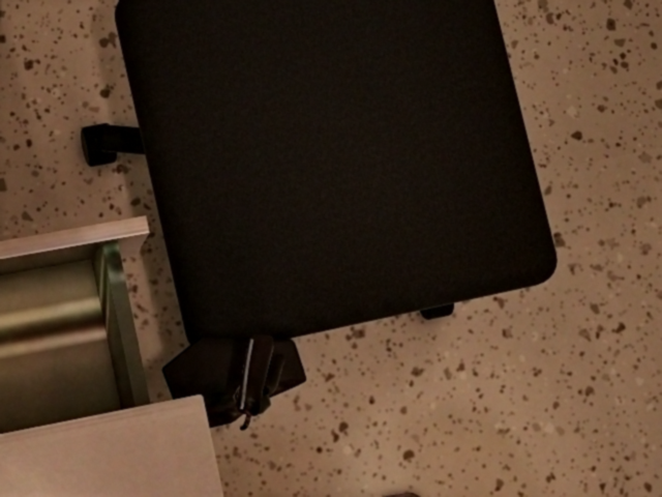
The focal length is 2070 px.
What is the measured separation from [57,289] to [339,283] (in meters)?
0.368

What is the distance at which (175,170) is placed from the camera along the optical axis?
2377 millimetres

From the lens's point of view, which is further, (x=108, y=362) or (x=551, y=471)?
(x=551, y=471)

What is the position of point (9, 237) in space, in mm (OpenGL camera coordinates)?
(-436, 15, -2804)

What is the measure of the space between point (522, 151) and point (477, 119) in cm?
6.8

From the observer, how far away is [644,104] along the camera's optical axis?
304.2 cm

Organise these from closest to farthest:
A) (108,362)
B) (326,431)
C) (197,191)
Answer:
(108,362) → (197,191) → (326,431)

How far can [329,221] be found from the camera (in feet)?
7.899

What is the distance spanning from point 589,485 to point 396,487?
0.925 ft

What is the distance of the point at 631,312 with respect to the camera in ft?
9.796

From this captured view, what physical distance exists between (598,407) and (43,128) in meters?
0.877

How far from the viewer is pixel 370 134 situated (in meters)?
2.436

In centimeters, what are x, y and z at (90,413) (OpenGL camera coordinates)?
(-25.3, -17.3, -217.2)

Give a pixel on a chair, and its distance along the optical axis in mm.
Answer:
(284,142), 2411 mm

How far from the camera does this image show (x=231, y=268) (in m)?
2.373

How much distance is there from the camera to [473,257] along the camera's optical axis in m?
2.439

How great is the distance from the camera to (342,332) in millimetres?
2886

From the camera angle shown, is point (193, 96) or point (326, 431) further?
point (326, 431)
